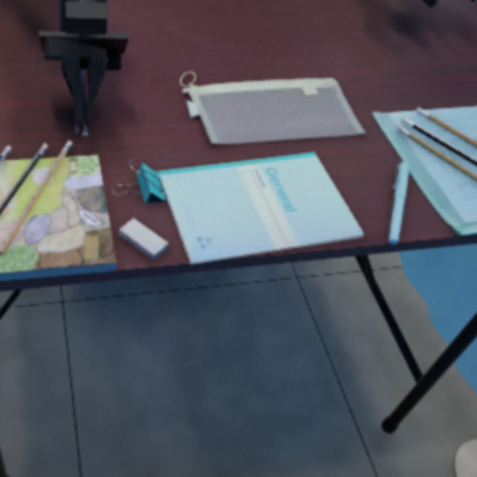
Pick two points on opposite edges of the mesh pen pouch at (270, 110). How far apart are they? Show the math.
True span ≈ 23.0 cm
Edges: (189, 107), (354, 114)
Apparent span = √((354 - 189)² + (114 - 107)²) = 165 px
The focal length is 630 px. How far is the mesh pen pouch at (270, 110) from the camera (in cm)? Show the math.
Distance = focal length · true span / apparent span = 630 · 23.0 / 165 = 87.8 cm
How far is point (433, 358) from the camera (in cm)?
150.1
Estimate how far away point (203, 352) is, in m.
1.462
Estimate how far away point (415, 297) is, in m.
1.615
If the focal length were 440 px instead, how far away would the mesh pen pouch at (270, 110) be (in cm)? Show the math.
Distance = focal length · true span / apparent span = 440 · 23.0 / 165 = 61.3 cm
